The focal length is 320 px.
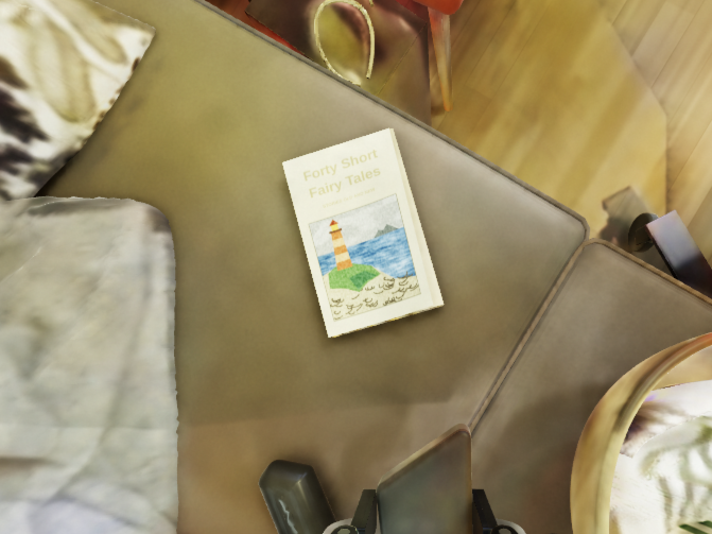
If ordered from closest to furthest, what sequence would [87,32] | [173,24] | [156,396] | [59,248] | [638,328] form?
1. [638,328]
2. [156,396]
3. [59,248]
4. [87,32]
5. [173,24]

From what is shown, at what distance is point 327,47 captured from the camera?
0.615 meters

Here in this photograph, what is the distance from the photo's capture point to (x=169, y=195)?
45.4 centimetres

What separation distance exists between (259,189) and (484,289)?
28.5 centimetres

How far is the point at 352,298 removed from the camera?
13.39 inches

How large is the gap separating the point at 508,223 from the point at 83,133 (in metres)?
0.514

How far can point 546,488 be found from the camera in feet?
0.878

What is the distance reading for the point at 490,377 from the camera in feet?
1.029

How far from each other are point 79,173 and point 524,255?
54.1 cm

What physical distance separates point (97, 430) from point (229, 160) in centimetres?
32.3

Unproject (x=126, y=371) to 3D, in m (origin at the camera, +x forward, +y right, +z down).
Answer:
(0.386, -0.230, 0.119)

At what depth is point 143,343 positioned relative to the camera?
0.400 m

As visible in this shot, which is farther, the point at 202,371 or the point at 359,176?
the point at 202,371

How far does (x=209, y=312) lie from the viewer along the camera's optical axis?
0.411 m

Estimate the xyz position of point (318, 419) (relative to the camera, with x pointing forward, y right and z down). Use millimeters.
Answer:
(350, -34, 175)

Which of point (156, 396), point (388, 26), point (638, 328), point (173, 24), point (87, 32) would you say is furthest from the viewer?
point (388, 26)

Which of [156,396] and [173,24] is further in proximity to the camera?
[173,24]

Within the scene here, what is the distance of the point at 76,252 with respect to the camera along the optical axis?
419mm

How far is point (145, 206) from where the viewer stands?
449 mm

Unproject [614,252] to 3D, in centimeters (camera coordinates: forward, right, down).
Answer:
(30.5, 29.1, -1.6)

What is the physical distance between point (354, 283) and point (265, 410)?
178mm

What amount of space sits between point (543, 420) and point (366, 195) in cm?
30.5

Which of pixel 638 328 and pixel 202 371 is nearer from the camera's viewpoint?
pixel 638 328
